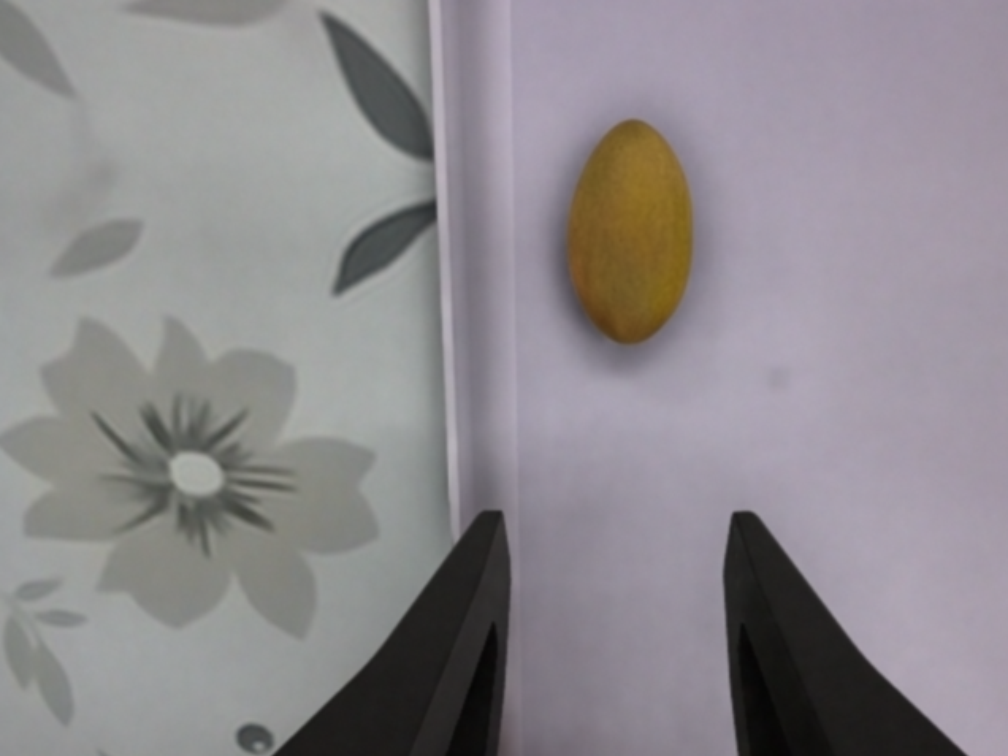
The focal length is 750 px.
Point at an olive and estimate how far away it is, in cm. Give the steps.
Pixel: (631, 186)
Opposite edges: (630, 118), (630, 345)
Size in the image = 345 − 118 = 227 px
Real size ≈ 3.8 cm
Distance = focal length × real size ÷ size in the image = 750 × 3.8 ÷ 227 = 12.6 cm
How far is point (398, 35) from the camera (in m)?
0.141
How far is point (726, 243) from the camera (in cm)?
14.8
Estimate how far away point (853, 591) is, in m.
0.168
